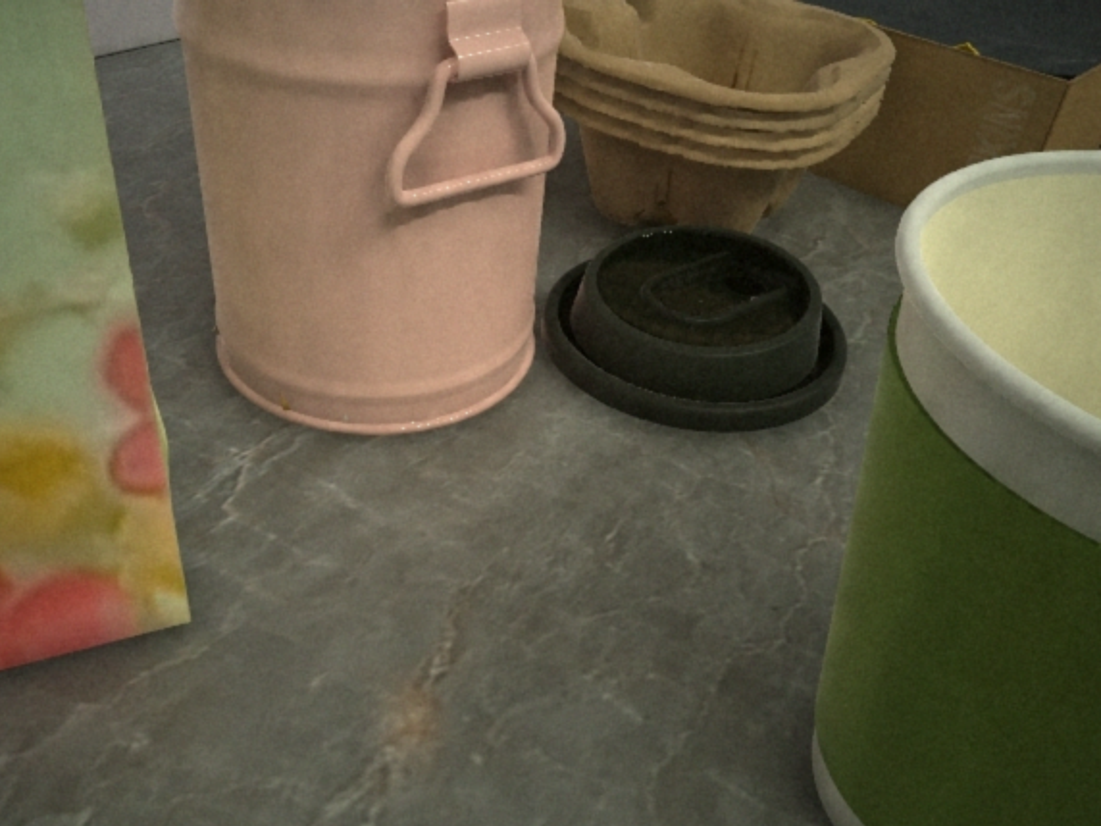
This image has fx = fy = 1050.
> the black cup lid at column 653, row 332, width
3.6 in
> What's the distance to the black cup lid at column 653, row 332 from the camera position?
11.4 in
